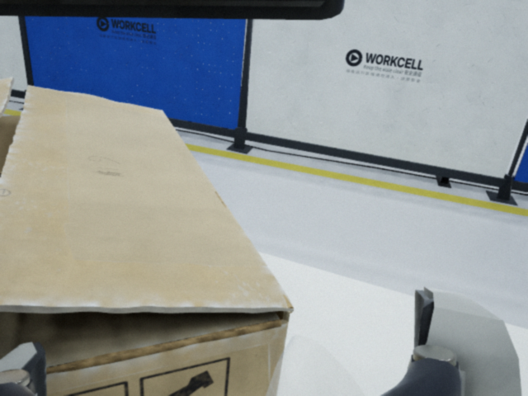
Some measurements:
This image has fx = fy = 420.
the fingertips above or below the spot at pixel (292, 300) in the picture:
below
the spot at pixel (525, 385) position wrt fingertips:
right 23.2 cm, down 11.8 cm and forward 21.4 cm
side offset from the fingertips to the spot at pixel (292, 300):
right 3.8 cm
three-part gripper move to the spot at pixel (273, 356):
right 1.3 cm, down 1.7 cm and forward 3.5 cm
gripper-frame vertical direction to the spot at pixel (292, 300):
down
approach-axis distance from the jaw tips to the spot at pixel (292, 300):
28.7 cm
